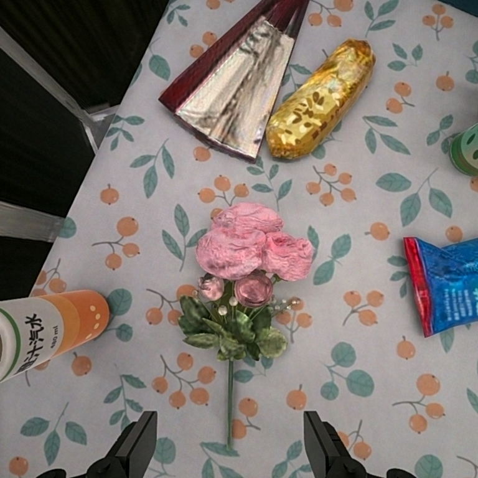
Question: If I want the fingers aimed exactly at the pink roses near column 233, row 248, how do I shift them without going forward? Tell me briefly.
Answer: 0.0 centimetres right and 10.9 centimetres up should do it.

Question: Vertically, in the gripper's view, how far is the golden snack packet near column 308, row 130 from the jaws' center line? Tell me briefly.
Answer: That's 26.9 centimetres up, gripper frame.

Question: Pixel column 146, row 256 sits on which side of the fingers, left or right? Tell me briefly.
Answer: Should be left.

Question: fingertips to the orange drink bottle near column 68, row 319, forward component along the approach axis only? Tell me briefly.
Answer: Something like 9.0 centimetres.

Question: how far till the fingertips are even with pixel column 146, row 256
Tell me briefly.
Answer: 17.6 centimetres ahead.

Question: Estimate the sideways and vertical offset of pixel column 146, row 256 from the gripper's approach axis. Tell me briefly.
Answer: Go 12.0 centimetres left and 10.5 centimetres up.

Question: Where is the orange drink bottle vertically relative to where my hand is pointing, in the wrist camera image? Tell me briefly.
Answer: 4.1 centimetres up relative to the gripper axis.

